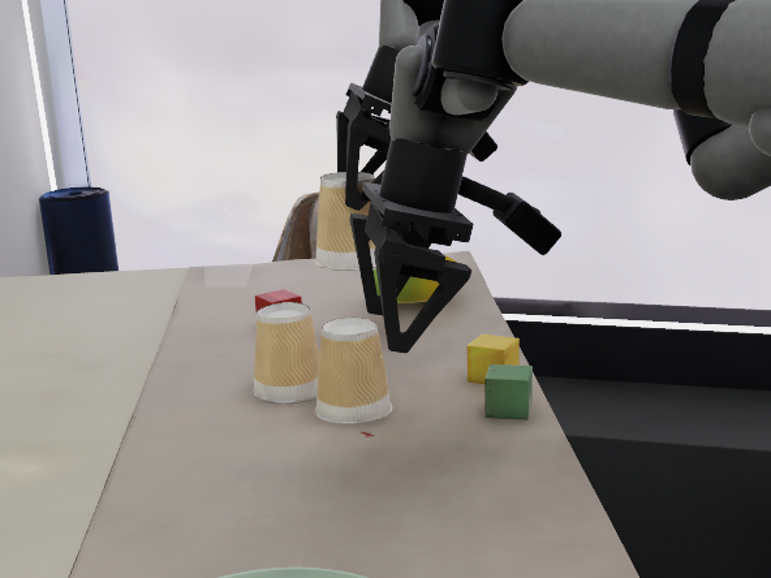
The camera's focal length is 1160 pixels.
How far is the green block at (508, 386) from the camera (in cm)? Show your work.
Real span ≈ 5.2 cm
Opposite edges: (508, 364), (508, 418)
Span in pixels = 418 - 364 = 54 px
Depth = focal length * real span / span in pixels = 1160 * 5.2 / 54 = 111.7 cm
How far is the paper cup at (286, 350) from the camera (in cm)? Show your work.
Real span ≈ 10.3 cm
Opposite edges: (284, 404), (289, 302)
Span in pixels = sqrt((289 - 284)^2 + (404 - 302)^2) = 102 px
Depth = focal length * real span / span in pixels = 1160 * 10.3 / 102 = 117.1 cm
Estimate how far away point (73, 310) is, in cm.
142.8
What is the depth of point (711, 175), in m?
1.150
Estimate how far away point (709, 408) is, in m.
2.246
